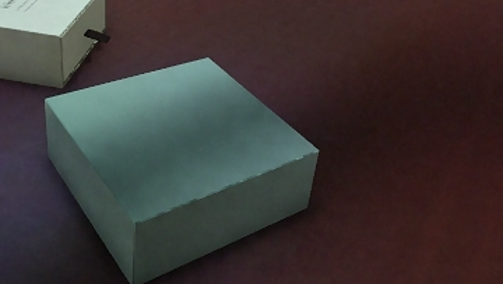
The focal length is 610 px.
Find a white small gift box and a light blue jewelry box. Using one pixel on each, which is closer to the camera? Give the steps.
White small gift box: at (13, 9), depth ≈ 36.5 cm
Light blue jewelry box: at (196, 126), depth ≈ 28.2 cm
Comparison: 28.2 < 36.5
Closer: light blue jewelry box
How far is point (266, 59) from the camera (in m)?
0.416
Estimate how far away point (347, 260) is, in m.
0.267
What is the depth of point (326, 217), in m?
0.289
